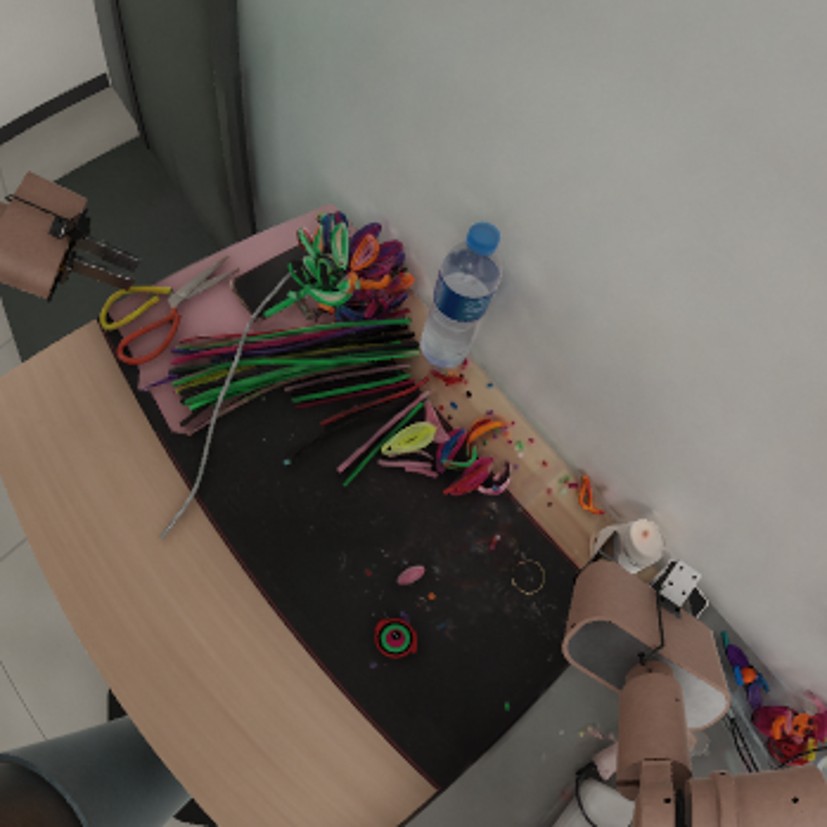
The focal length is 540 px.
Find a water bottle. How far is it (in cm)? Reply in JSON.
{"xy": [453, 313], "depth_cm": 56.3}
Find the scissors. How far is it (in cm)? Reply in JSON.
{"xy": [195, 285], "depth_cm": 62.3}
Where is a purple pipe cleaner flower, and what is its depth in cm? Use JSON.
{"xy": [394, 273], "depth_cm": 68.6}
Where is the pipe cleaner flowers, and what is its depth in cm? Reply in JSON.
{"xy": [321, 273], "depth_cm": 59.9}
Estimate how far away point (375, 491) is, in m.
0.587
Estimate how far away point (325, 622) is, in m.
0.515
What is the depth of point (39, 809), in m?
0.256
